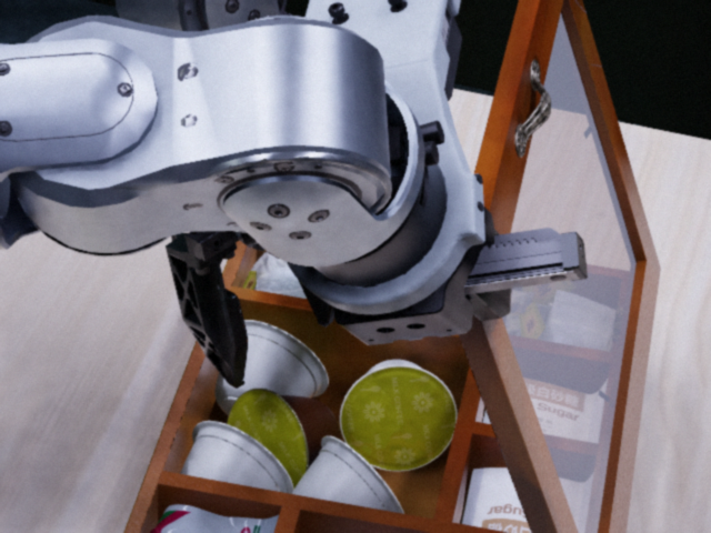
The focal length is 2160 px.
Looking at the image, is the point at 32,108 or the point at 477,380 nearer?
the point at 32,108

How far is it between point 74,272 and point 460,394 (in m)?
0.21

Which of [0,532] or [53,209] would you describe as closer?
[53,209]

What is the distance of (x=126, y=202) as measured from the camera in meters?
0.58

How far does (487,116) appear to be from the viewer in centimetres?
122.6

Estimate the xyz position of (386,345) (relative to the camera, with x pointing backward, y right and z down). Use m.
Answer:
(-1.010, 0.014, 0.037)

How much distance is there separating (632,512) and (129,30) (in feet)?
1.55

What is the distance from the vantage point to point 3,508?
0.96 metres

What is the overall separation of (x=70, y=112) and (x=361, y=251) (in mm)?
97

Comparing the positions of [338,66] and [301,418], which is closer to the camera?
[338,66]

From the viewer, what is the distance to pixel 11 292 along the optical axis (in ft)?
3.54

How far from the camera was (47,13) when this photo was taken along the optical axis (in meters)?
2.42

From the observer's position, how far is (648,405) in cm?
104.4

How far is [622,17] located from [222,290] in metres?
1.22

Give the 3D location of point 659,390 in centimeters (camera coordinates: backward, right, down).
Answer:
(-105.3, 14.8, 6.0)

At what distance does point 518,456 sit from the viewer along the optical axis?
779 millimetres

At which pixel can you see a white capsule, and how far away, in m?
(410, 413), 0.979 m

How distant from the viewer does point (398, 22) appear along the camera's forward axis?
26.81 inches
